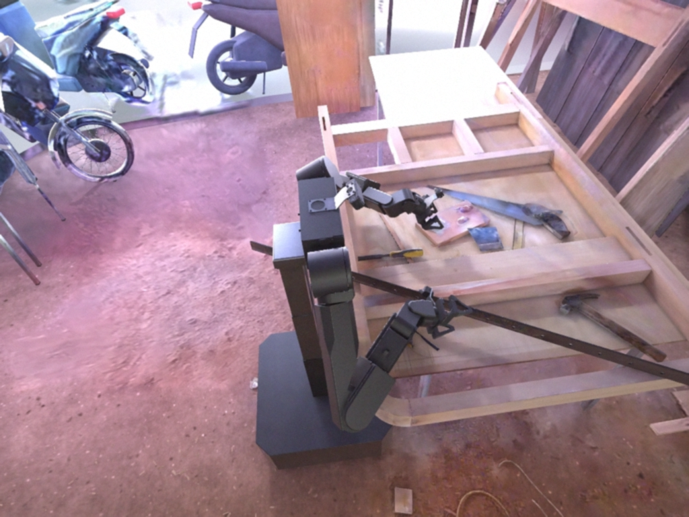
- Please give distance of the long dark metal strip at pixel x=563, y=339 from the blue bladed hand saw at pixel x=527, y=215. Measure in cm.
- 67 cm
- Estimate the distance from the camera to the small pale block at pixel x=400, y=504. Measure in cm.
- 175 cm
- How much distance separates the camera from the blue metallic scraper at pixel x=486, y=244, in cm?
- 160 cm
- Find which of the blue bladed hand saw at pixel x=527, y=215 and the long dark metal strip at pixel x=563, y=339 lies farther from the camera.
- the blue bladed hand saw
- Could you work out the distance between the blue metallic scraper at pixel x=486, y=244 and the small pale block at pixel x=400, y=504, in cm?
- 118 cm
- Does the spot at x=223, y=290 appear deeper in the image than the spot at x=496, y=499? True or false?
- true
